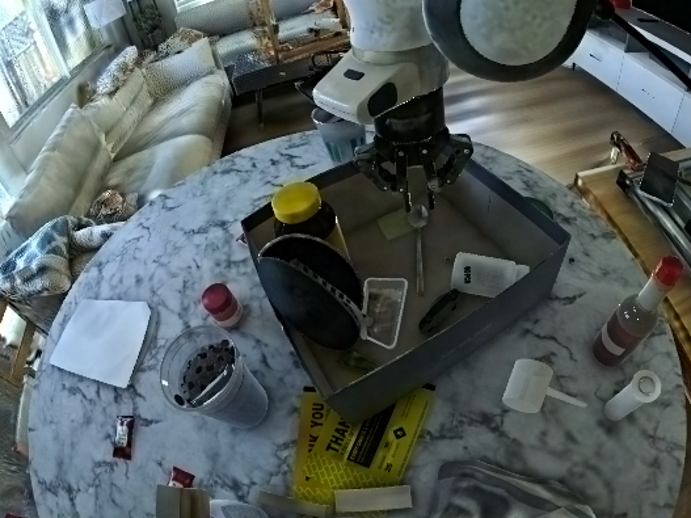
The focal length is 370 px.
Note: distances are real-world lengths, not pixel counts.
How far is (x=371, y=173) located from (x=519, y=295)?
0.212 meters

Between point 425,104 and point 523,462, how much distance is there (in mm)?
380

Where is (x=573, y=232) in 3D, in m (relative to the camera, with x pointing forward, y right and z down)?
(0.490, 0.344, -0.033)

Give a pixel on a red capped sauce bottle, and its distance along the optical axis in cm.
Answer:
[631, 333], 29.3 cm

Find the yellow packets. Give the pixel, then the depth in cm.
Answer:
(337, 442), 38.8 cm

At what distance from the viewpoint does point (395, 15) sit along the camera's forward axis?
0.239 meters

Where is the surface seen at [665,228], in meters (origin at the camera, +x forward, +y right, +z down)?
(0.451, 0.522, -0.034)

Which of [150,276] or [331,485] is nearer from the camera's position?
[331,485]

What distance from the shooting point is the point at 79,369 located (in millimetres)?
506

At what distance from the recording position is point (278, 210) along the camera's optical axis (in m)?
0.404

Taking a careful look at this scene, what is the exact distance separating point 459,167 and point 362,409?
0.931ft

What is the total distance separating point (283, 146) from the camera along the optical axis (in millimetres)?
791

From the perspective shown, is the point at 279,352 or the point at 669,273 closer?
the point at 669,273

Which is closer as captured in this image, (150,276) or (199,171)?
(150,276)

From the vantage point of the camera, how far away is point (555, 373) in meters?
0.376

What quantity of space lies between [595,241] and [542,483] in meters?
0.360

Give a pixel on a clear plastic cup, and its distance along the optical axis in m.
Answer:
(234,387), 0.345 m

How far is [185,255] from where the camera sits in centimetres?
63.3

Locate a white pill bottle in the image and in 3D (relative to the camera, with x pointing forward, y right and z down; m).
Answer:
(493, 278), at (0.424, 0.177, 0.026)

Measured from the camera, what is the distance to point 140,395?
0.471 m

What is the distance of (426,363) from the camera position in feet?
1.186
